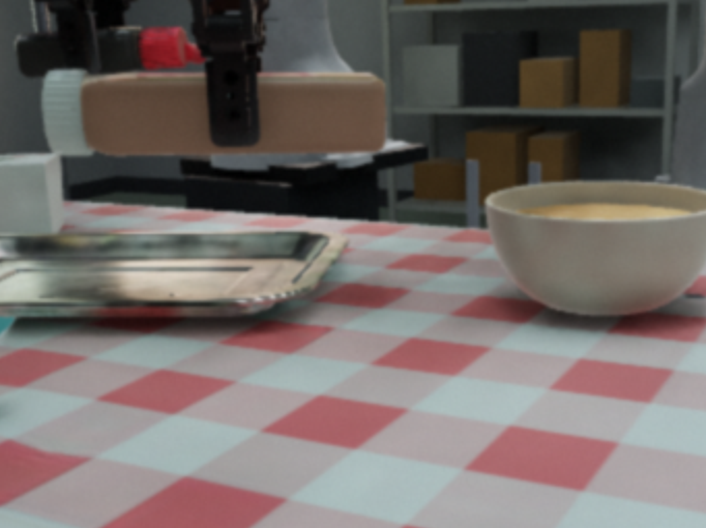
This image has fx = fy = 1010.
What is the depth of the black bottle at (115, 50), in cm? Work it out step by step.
Real size ~ 2.6 cm
Edges: (99, 52), (142, 48)
Size in pixels = sqrt((142 - 99)**2 + (52 - 48)**2) = 43 px
Depth = focal length * real size / size in pixels = 1010 * 2.6 / 43 = 61.1 cm
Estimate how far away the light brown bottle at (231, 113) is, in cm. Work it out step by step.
Real size ~ 13.6 cm
Edges: (81, 113), (384, 113)
Size in pixels = 384 - 81 = 303 px
Depth = focal length * real size / size in pixels = 1010 * 13.6 / 303 = 45.3 cm
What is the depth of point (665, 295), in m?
0.472
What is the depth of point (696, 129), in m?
0.740
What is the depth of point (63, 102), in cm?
45.3
